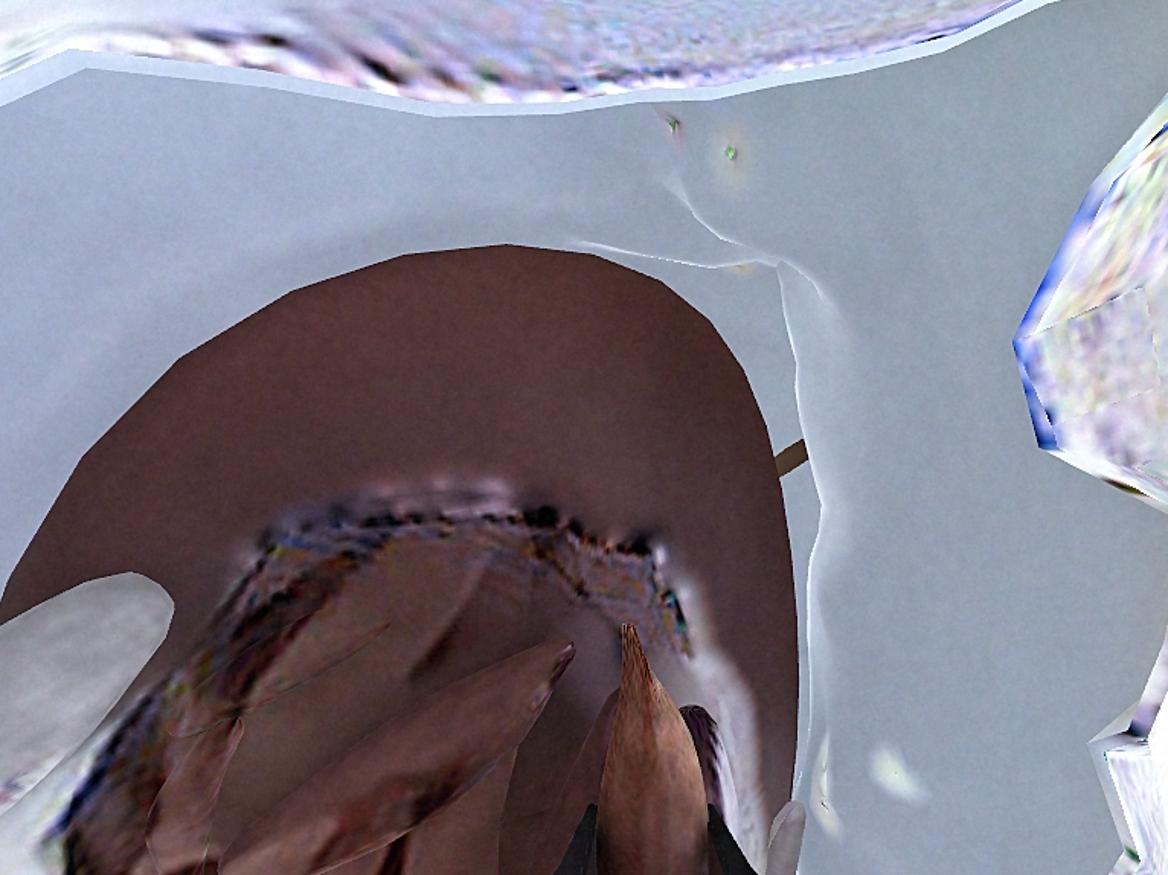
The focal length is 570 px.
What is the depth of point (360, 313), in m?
0.157
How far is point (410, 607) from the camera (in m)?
0.149
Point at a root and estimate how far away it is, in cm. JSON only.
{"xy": [645, 869], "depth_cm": 13.9}
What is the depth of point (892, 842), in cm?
17.8
